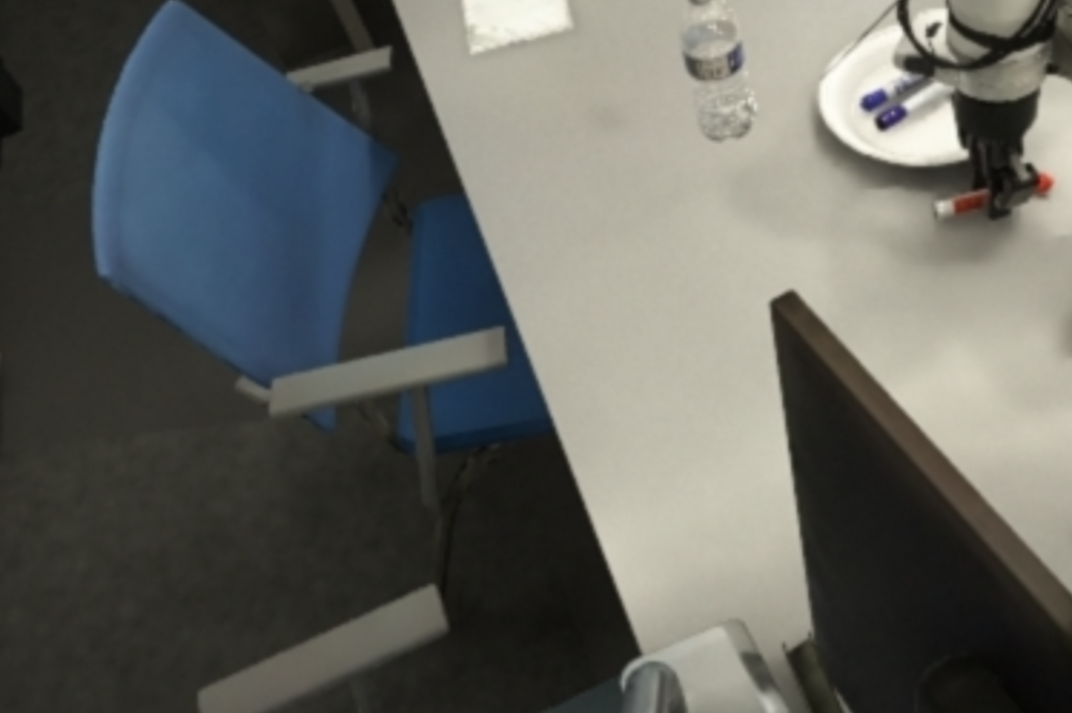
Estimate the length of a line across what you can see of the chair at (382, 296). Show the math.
Actual size ≈ 64.9 cm
Edge pixels: (135, 51), (525, 438)
Size in the image = √((525 - 135)² + (438 - 51)²) = 549 px
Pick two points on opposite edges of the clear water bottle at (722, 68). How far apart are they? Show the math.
Actual size ≈ 6.0 cm
Edge pixels: (688, 76), (744, 64)
Size in the image = √((744 - 688)² + (76 - 64)²) = 57 px
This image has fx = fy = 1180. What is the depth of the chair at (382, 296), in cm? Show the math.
Depth = focal length · actual size / size in the image = 1180 · 64.9 / 549 = 139.5 cm
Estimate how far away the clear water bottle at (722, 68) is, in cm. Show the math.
Depth = focal length · actual size / size in the image = 1180 · 6.0 / 57 = 124.2 cm
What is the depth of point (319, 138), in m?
1.580
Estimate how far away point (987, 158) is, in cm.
109.3
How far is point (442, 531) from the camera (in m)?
1.614
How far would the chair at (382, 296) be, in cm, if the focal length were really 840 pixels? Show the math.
Depth = focal length · actual size / size in the image = 840 · 64.9 / 549 = 99.3 cm
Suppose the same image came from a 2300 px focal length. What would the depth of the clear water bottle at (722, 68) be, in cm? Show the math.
Depth = focal length · actual size / size in the image = 2300 · 6.0 / 57 = 242.1 cm
